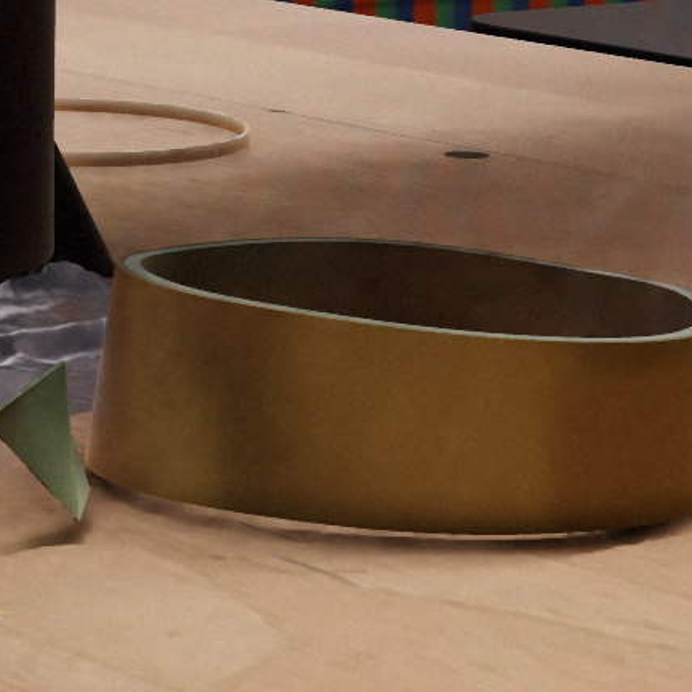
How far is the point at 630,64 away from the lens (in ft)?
3.157

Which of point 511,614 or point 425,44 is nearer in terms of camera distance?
point 511,614

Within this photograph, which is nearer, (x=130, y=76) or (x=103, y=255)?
(x=103, y=255)

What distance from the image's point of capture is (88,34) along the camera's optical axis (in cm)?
98.8

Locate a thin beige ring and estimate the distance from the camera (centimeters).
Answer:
(120, 159), 77.7 centimeters

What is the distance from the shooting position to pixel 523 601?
0.464 metres

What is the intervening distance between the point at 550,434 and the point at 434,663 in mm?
59

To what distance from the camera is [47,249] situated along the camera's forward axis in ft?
2.024

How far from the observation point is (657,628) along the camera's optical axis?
1.488 feet

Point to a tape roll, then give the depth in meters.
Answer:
[438,364], 0.482 meters

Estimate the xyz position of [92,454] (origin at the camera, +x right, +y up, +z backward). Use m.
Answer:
(-0.034, -0.014, -0.515)

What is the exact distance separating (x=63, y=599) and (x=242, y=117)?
1.319 ft

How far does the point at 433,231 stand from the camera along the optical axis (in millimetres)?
715

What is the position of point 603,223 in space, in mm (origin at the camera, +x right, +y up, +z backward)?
(49, 23, -730)

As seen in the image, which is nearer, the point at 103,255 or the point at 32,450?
the point at 32,450

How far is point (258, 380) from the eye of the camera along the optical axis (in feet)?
1.603

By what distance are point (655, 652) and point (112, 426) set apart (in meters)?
0.095

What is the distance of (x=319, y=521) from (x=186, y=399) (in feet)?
0.077

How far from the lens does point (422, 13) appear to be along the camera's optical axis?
1856mm
